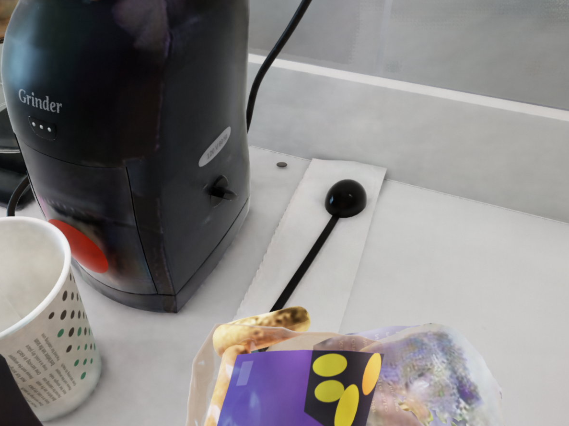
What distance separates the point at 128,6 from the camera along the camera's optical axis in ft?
0.699

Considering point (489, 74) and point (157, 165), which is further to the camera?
point (489, 74)

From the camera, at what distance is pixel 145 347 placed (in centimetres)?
32.4

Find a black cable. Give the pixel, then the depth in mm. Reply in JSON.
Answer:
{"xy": [299, 16], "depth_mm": 328}

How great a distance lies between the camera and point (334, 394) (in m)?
0.129

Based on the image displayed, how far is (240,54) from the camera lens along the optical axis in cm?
30.0

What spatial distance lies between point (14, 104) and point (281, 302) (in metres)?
0.224

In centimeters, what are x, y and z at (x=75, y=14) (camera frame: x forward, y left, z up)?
(21.2, 10.2, 9.7)

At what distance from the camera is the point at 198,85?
254mm

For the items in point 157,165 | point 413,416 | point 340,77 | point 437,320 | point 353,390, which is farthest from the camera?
point 340,77

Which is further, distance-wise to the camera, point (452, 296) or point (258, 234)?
point (258, 234)

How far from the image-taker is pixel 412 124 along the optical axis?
1.358 ft

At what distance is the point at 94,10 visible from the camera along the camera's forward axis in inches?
8.32

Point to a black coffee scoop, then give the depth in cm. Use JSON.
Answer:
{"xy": [352, 202], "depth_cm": 41.4}

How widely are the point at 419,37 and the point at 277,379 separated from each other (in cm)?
33.6

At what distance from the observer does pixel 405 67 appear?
398mm

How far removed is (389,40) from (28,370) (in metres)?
0.365

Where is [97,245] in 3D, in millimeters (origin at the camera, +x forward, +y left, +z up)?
(282, 122, -21)

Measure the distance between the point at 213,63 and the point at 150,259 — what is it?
0.439 feet
